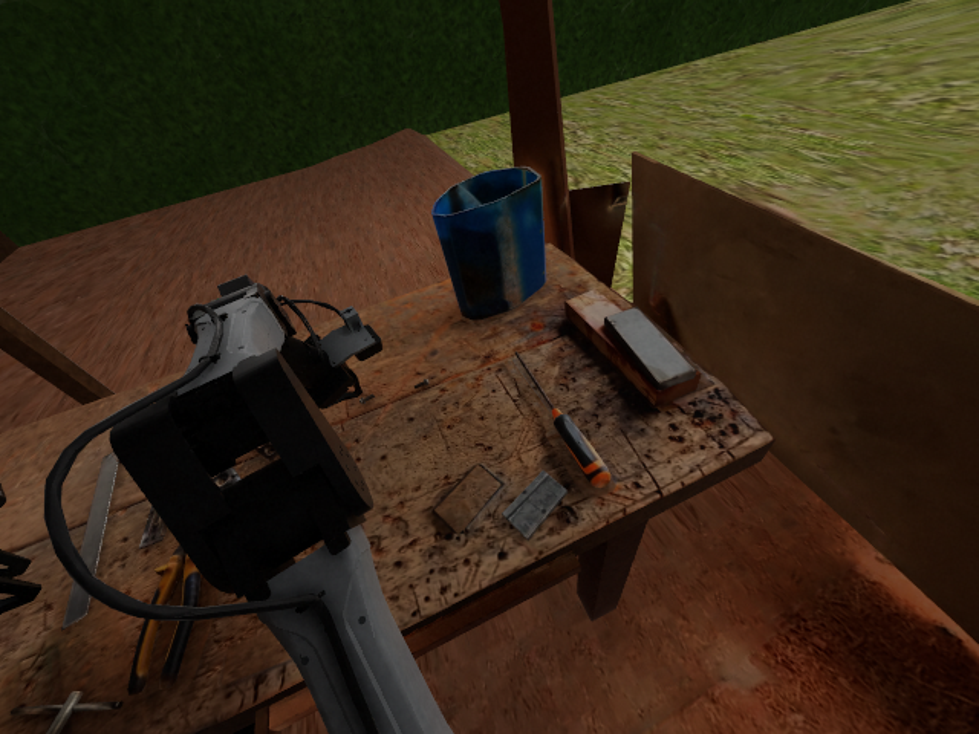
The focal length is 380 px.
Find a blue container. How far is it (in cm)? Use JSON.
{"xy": [507, 242], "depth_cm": 69.3}
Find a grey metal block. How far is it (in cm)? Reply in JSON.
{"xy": [528, 516], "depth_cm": 48.4}
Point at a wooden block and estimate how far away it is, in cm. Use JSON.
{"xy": [595, 311], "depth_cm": 69.7}
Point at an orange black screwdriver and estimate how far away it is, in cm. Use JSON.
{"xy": [595, 470], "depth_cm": 48.8}
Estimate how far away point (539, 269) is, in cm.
79.6
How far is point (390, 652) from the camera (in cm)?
21.8
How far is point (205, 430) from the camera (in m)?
0.228
